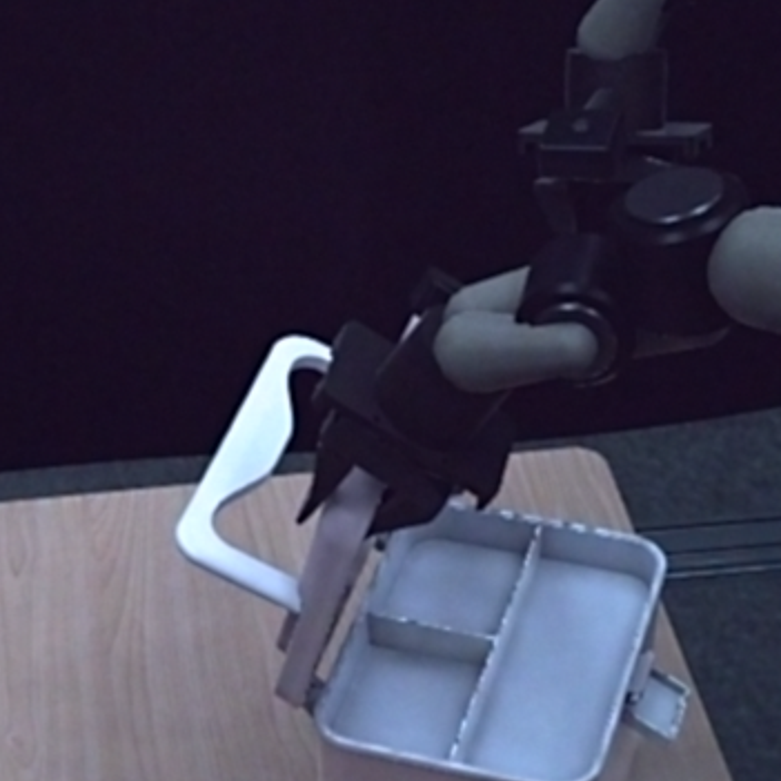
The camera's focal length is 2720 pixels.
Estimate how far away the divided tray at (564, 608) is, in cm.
152.3
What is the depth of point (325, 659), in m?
1.698
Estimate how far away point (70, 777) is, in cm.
162.7
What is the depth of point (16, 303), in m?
2.798
